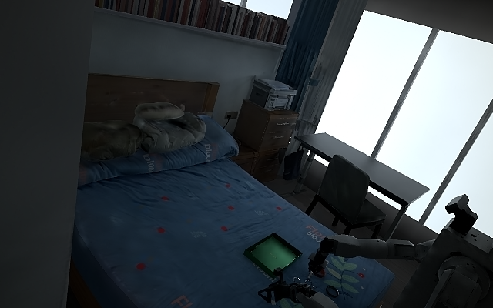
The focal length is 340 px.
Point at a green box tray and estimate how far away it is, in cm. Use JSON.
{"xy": [269, 249], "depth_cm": 200.8}
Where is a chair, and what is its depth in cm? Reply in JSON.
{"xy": [349, 206], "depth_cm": 276.5}
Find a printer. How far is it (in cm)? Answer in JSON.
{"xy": [273, 89], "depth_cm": 336.7}
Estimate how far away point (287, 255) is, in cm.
200.9
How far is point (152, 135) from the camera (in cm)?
231.4
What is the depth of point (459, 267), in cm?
116.4
